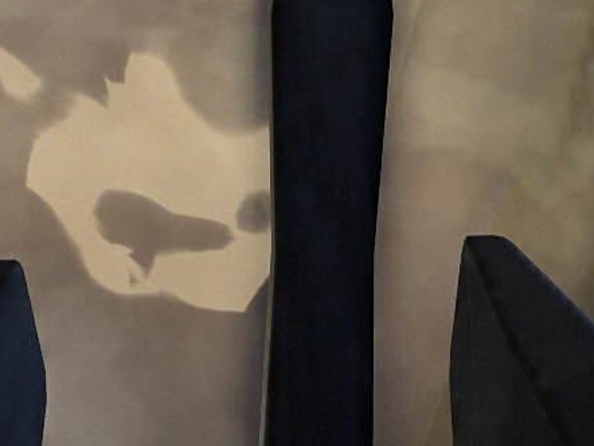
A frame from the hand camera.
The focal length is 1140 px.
What's the additional depth of point <569, 199> compared with point <518, 442>? [metres] 0.102 m
How far off is point <379, 100> from whoever took this picture? [metres] 0.150 m
For this image, determine the depth of point <531, 306>. [metres] 0.066 m
Give me the direct distance from point <339, 141> to point <531, 306>. [metres] 0.085 m
Length of the straight line joining point <453, 426> and point <379, 100>? [metres] 0.071 m
depth from camera for point <453, 426>
[metres] 0.085 m
Depth of point <339, 141> from the viewer? [metres] 0.150 m
what is distance of point <359, 200> to the camera
[metres] 0.153 m
